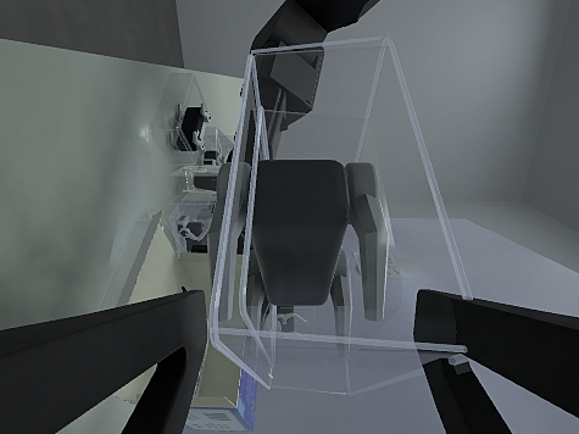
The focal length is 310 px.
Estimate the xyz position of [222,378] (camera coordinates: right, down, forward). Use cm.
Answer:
(-8.2, 19.8, 39.5)

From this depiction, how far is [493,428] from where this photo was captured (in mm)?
55

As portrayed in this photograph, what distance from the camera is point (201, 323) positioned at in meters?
0.076

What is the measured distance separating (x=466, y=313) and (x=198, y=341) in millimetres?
57

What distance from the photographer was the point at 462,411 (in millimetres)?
58

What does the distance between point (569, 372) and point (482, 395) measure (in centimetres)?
3.0

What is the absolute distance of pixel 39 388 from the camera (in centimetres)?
3.1

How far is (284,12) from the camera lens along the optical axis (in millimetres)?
487

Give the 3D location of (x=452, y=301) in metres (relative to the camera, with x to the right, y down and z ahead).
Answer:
(0.031, 0.016, 0.059)

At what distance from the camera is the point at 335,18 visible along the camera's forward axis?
48.0 centimetres

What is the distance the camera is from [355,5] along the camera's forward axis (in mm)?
428

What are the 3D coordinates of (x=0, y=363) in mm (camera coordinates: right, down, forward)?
(-24, 12, 27)

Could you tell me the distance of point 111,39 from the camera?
158.5 cm

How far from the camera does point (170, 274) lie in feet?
0.901

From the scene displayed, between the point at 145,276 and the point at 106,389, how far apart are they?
8.18 inches

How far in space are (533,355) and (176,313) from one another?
0.187ft

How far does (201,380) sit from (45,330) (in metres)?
0.411

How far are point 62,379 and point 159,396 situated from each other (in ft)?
0.106
